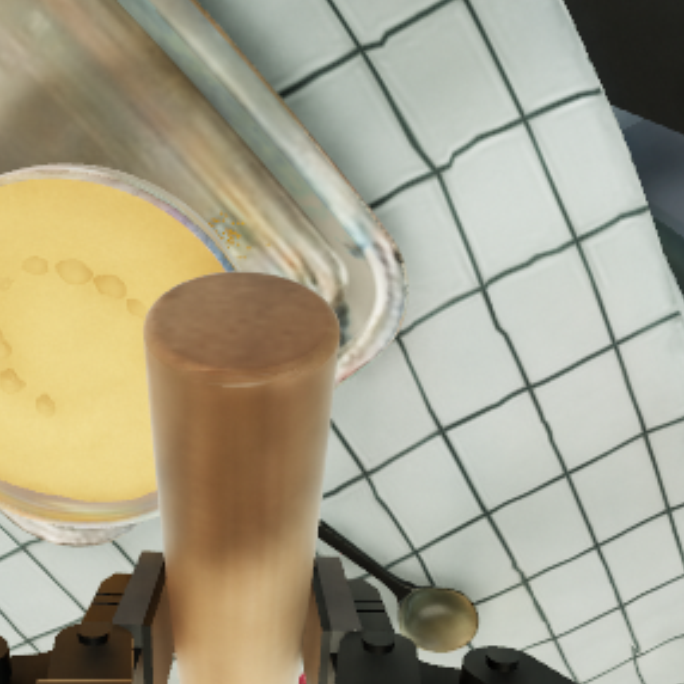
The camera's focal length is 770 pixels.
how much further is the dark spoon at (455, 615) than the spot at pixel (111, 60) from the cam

108 millimeters

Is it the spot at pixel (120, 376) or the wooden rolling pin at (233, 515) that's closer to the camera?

the wooden rolling pin at (233, 515)

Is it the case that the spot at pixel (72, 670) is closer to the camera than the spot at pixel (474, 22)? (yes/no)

yes

